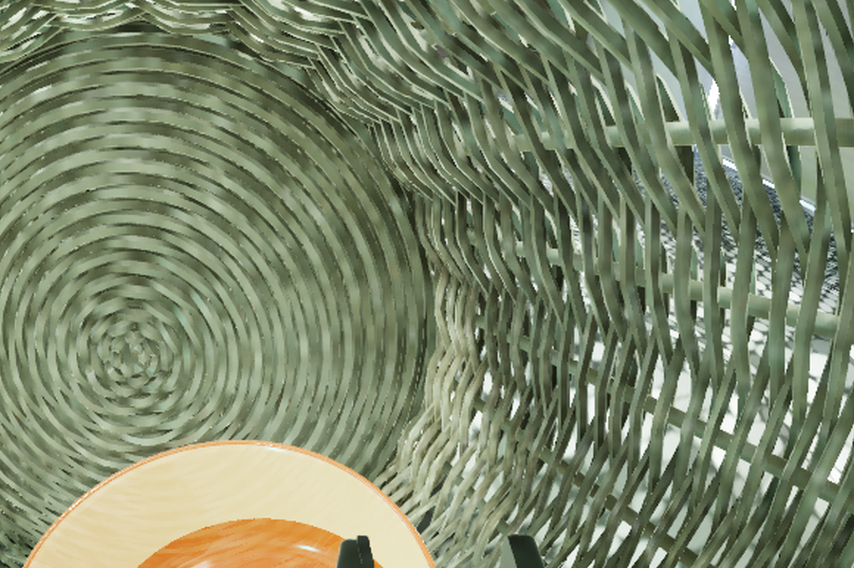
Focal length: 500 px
<question>Given the gripper's current pointing direction, how far ahead of the fingertips is the wicker trash can located at (x=97, y=306)?</question>
<answer>2.8 cm</answer>
<question>I need the distance from the fingertips to point (x=526, y=480).</question>
<answer>3.2 cm</answer>
<question>The wicker trash can located at (x=97, y=306): lateral and vertical shift needed to align the TCP?</question>
<answer>left by 9.1 cm, up by 5.4 cm</answer>
<question>How much approach distance remains between the fingertips and point (x=354, y=140)?</question>
<answer>4.8 cm</answer>
